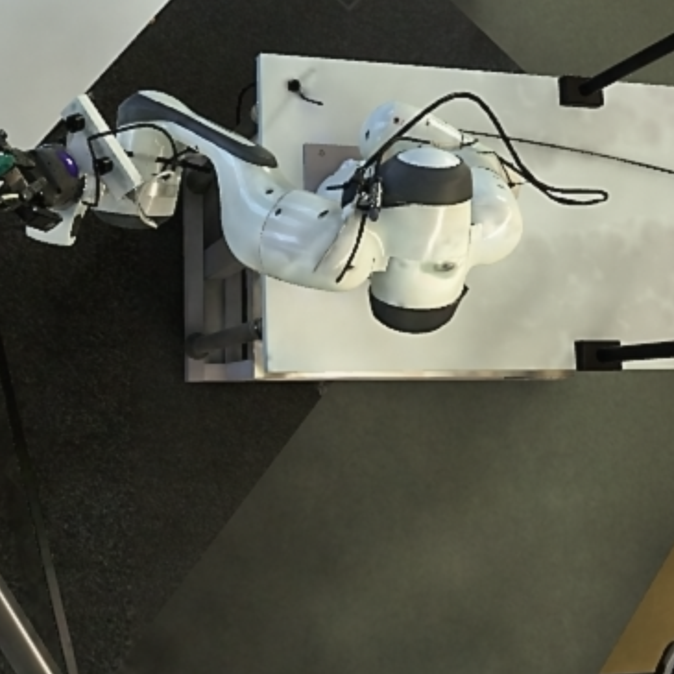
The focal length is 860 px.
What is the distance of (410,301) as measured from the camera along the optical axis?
3.284ft

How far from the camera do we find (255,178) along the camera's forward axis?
39.56 inches

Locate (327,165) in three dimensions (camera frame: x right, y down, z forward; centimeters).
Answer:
(-2.1, -32.4, 161.3)

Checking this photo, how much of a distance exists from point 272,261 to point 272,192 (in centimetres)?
8.1

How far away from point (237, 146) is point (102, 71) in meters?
0.62

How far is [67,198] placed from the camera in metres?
1.04

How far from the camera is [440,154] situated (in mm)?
961

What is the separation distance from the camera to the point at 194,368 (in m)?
2.18

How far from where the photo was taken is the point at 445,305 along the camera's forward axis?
1.02 m

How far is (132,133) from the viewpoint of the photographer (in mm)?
1090

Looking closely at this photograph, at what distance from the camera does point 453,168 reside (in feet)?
3.11

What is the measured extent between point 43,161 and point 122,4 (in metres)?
0.65

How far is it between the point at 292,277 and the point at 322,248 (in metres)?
0.06

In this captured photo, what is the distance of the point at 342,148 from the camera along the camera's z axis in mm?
1627

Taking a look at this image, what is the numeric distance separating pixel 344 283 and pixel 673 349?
861mm

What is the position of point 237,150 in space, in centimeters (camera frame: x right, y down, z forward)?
(-12.0, -22.5, 101.7)

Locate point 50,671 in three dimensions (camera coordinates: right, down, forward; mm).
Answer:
(-198, 230, 586)
